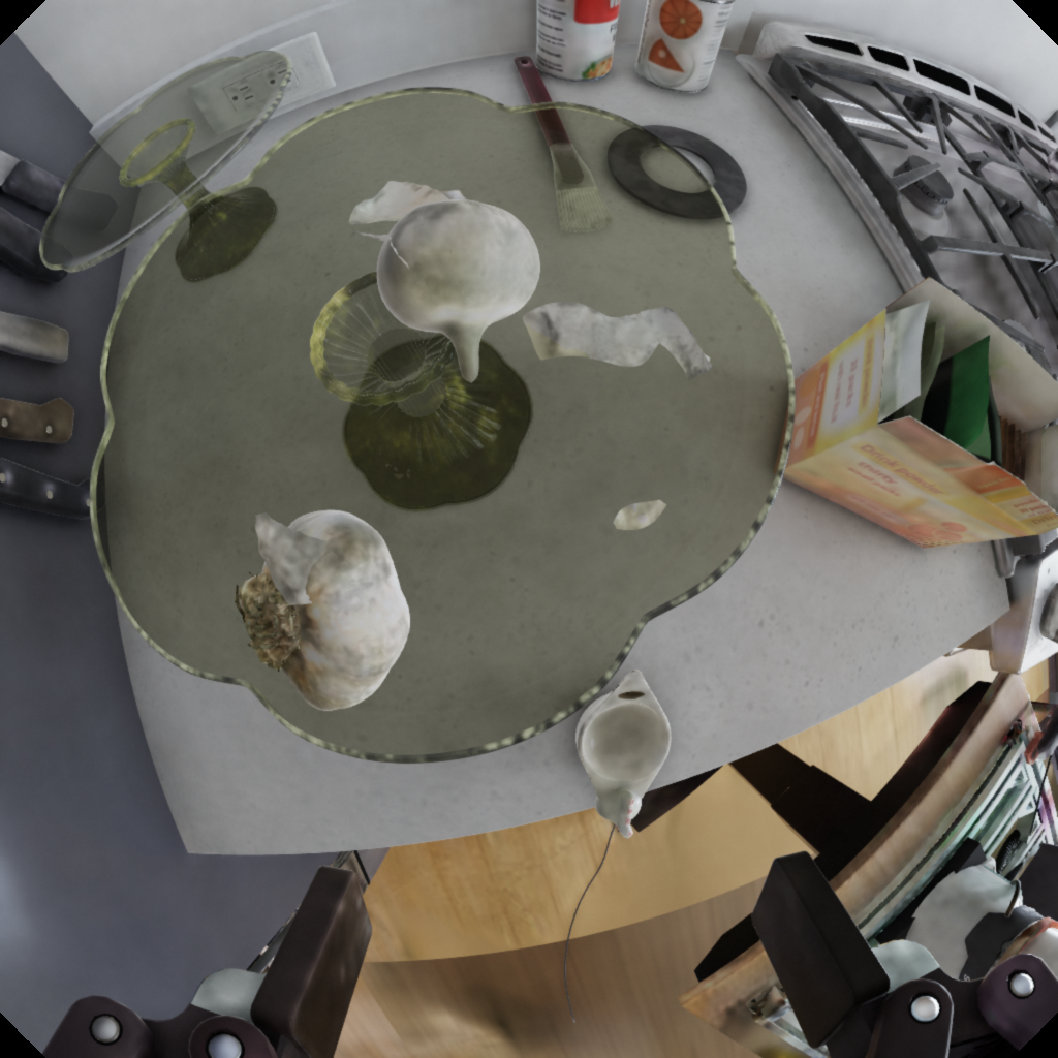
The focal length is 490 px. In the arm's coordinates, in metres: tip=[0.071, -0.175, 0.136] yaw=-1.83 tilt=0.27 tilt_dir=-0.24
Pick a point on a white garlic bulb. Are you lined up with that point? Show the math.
White garlic bulb: pixel (423, 262)
Spot straight below the gripper: (547, 694)
Error right in the picture ≈ -0.038 m
Error up in the picture ≈ 0.148 m
Picture right, in the arm's axes = (cos(yaw), sin(yaw)) = (cos(-1.83), sin(-1.83)) = (-0.256, -0.967)
Picture up, in the arm's axes = (-sin(yaw), cos(yaw)) = (0.967, -0.256)
Move = error right × picture right + error up × picture up = -0.038 × (-0.256, -0.967) + 0.148 × (0.967, -0.256) = (0.153, -0.001) m
Target = tip + move = (0.071, -0.175) + (0.153, -0.001) = (0.224, -0.176) m
Distance to move = √(0.153² + (-0.001)²) = 0.153 m
Lined up (within 0.02 m)? 0.153 ≥ 0.02, so no
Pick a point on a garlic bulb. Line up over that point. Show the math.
Garlic bulb: pixel (336, 583)
Spot straight below the gripper: (547, 694)
Error right in the picture ≈ -0.057 m
Error up in the picture ≈ 0.062 m
Picture right, in the arm's axes = (cos(yaw), sin(yaw)) = (cos(-1.83), sin(-1.83)) = (-0.256, -0.967)
Picture up, in the arm's axes = (-sin(yaw), cos(yaw)) = (0.967, -0.256)
Move = error right × picture right + error up × picture up = -0.057 × (-0.256, -0.967) + 0.062 × (0.967, -0.256) = (0.075, 0.039) m
Target = tip + move = (0.071, -0.175) + (0.075, 0.039) = (0.146, -0.136) m
Distance to move = √(0.075² + 0.039²) = 0.085 m
Lined up already (within 0.02 m)? 0.085 ≥ 0.02, so no
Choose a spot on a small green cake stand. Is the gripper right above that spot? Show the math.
Small green cake stand: pixel (184, 125)
Spot straight below the gripper: (547, 694)
Error right in the picture ≈ -0.238 m
Error up in the picture ≈ 0.352 m
Picture right, in the arm's axes = (cos(yaw), sin(yaw)) = (cos(-1.83), sin(-1.83)) = (-0.256, -0.967)
Picture up, in the arm's axes = (-sin(yaw), cos(yaw)) = (0.967, -0.256)
Move = error right × picture right + error up × picture up = -0.238 × (-0.256, -0.967) + 0.352 × (0.967, -0.256) = (0.401, 0.140) m
Target = tip + move = (0.071, -0.175) + (0.401, 0.140) = (0.472, -0.035) m
Distance to move = √(0.401² + 0.140²) = 0.425 m
Lined up (within 0.02 m)? 0.425 ≥ 0.02, so no
